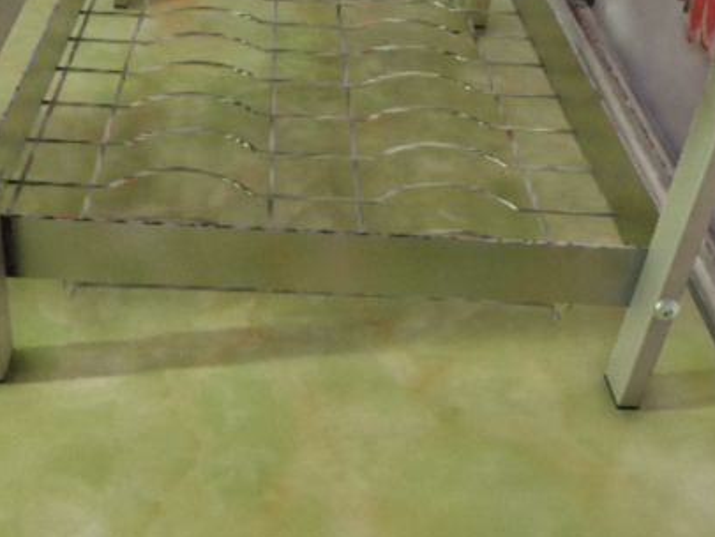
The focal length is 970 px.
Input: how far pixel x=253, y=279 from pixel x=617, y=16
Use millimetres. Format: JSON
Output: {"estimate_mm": 467}
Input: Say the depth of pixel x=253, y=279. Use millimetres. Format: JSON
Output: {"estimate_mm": 385}
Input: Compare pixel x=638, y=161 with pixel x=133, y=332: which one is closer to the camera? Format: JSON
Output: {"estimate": "pixel x=133, y=332"}
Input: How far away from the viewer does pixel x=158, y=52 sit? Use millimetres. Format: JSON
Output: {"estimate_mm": 636}
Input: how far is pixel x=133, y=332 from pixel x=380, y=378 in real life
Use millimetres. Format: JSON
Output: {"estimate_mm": 110}
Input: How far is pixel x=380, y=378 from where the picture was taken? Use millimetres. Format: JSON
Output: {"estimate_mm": 415}
